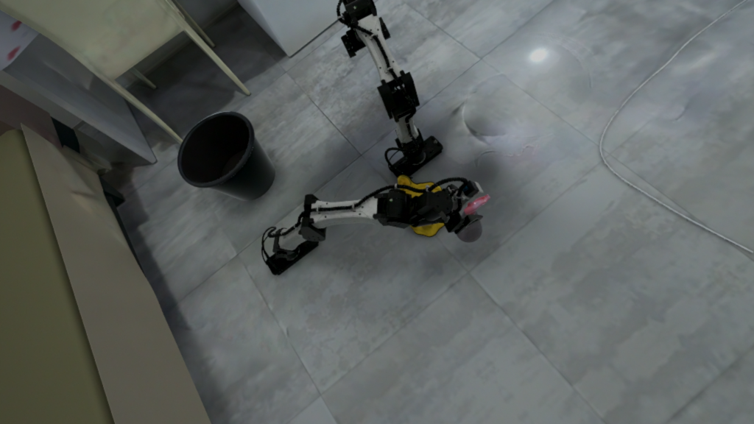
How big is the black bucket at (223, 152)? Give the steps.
Physical size: about 28.8 cm
Opposite edges: (218, 192), (241, 114)
Size in pixels = sqrt((241 - 218)^2 + (192 - 114)^2) = 81 px
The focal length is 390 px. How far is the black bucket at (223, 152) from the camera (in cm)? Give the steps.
Depth = focal length * physical size / size in pixels = 390 * 28.8 / 81 = 138.7 cm
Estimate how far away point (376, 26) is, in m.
0.983
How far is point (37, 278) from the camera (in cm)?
107.1
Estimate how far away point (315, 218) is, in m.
0.973
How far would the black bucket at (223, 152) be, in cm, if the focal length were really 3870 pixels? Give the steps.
Depth = focal length * physical size / size in pixels = 3870 * 28.8 / 81 = 1376.0 cm
